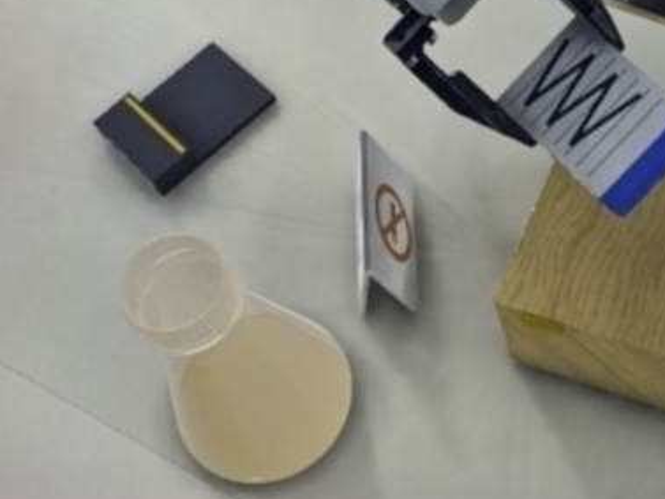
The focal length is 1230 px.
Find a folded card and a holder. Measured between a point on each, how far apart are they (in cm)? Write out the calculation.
Folded card: at (388, 187), depth ≈ 73.5 cm
Holder: at (138, 131), depth ≈ 80.3 cm
Difference in the image plane ≈ 17.1 cm
Depth difference = 80.3 - 73.5 = 6.8 cm
Straight-line distance = sqrt(difference in the image plane^2 + depth difference^2) = sqrt(17.1^2 + 6.8^2) = 18.4 cm
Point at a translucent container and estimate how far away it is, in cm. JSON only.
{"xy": [293, 397], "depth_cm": 65.3}
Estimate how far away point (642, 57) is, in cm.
79.3
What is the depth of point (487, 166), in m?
0.77
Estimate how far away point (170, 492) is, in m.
0.70
